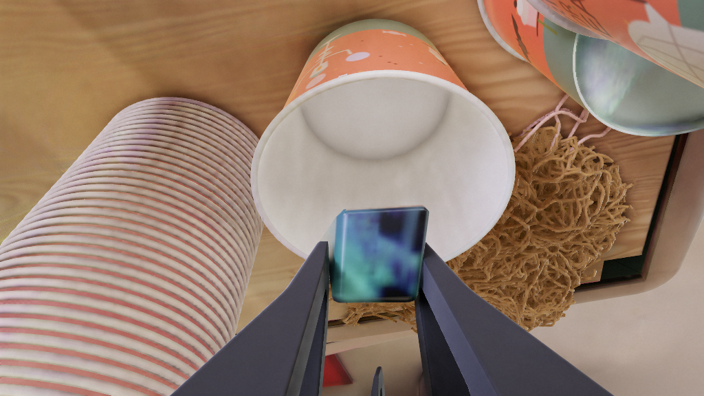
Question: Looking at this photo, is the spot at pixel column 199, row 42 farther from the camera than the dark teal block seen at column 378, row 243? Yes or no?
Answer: yes

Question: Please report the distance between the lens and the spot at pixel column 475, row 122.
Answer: Depth: 303 mm.

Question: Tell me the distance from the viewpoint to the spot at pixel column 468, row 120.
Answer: About 320 mm from the camera.

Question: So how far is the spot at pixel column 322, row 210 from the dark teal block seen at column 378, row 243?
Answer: Roughly 227 mm in a straight line.

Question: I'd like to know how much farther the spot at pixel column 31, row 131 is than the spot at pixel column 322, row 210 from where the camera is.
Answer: 53 mm, approximately.

